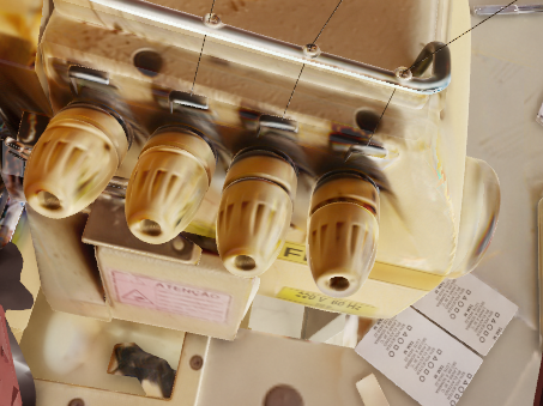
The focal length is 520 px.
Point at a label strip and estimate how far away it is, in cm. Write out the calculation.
Location: (408, 335)
Endpoints: (376, 321), (463, 391)
Span in pixels = √((463 - 376)² + (391 - 321)²) = 112 px
True span ≈ 7.5 cm
Depth = focal length · true span / span in pixels = 520 · 7.5 / 112 = 34.8 cm
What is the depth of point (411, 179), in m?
0.188
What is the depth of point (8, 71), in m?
0.165
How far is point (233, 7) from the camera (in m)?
0.169
